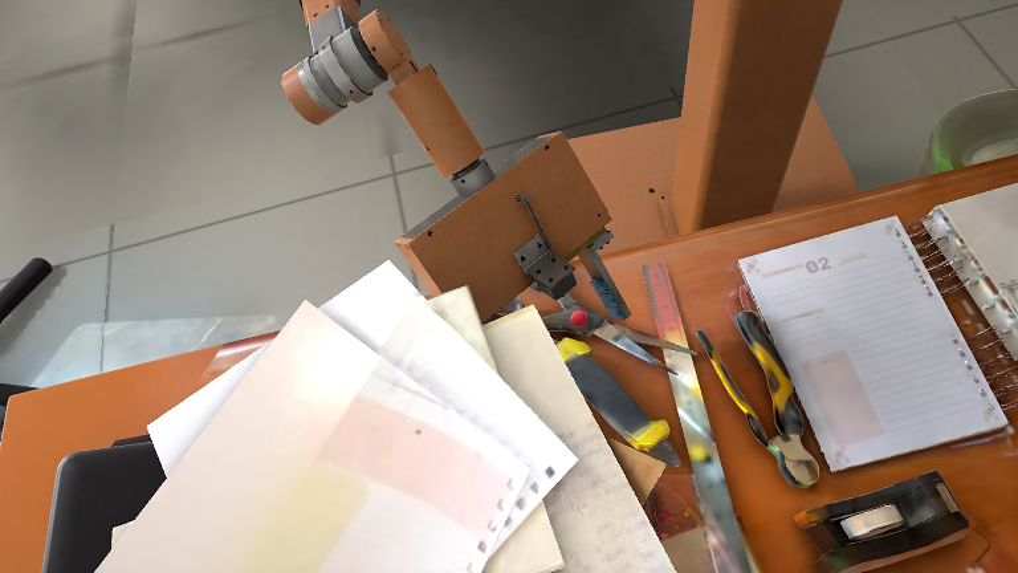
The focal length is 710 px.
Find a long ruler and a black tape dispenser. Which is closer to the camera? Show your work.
Long ruler: at (703, 448), depth ≈ 62.2 cm
Black tape dispenser: at (848, 529), depth ≈ 53.7 cm
Depths: 53.7 < 62.2
Closer to the camera: black tape dispenser
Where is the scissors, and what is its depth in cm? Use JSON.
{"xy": [597, 324], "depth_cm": 68.4}
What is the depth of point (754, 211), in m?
1.182
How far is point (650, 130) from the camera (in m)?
1.470
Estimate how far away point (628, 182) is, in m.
1.414
